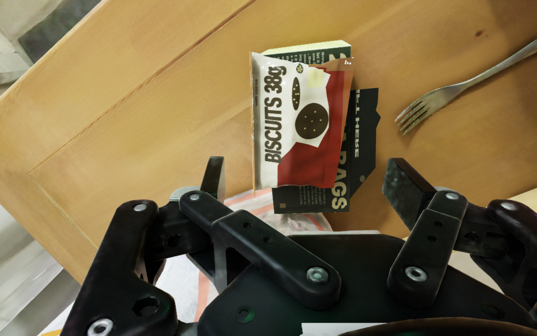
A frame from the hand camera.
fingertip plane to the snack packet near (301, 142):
0.045 m
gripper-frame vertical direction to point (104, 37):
up
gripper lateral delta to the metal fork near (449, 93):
0.157 m to the right
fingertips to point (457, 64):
0.211 m
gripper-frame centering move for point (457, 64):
0.160 m to the right; 0.034 m up
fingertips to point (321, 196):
0.030 m to the right; 0.067 m down; 0.072 m forward
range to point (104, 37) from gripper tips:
0.273 m
